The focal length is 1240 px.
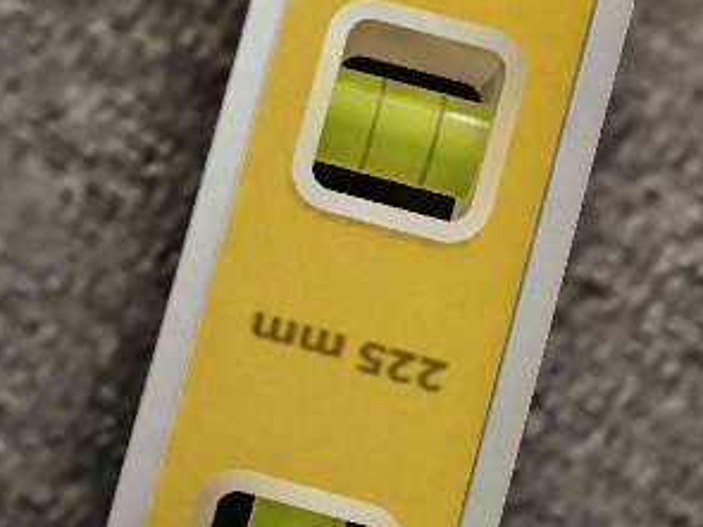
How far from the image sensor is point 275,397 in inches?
5.03

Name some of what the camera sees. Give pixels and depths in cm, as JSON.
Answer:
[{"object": "yellow spirit level", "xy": [308, 315], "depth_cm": 12.9}]

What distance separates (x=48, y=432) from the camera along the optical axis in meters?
0.142

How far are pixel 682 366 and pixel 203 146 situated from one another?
61mm

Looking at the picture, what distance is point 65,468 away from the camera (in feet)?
0.464

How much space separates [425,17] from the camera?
5.18 inches

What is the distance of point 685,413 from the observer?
14.7 cm

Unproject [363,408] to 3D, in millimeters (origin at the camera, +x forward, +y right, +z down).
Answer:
(128, 1, 15)

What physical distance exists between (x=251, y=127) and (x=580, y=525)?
60 mm

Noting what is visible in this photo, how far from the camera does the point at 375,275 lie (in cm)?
12.9

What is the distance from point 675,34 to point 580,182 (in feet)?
0.101

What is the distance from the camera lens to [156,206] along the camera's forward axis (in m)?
0.145

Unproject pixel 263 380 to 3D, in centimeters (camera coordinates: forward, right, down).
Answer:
(12.8, -0.9, 1.2)

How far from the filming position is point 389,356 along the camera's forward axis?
5.08 inches
